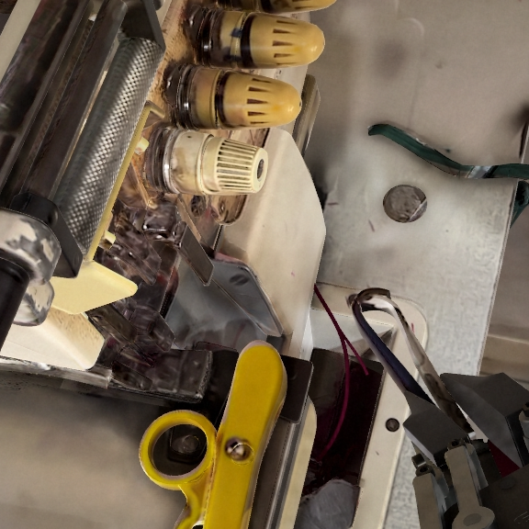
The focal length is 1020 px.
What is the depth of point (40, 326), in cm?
30.8
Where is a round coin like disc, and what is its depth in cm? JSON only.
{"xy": [398, 199], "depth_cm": 51.5}
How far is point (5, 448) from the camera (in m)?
0.373
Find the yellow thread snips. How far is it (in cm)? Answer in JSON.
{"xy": [221, 504], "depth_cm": 34.1}
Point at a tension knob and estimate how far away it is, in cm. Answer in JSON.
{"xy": [275, 33], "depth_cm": 35.6}
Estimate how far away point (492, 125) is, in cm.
53.7
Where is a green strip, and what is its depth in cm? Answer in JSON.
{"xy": [447, 166], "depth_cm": 52.3}
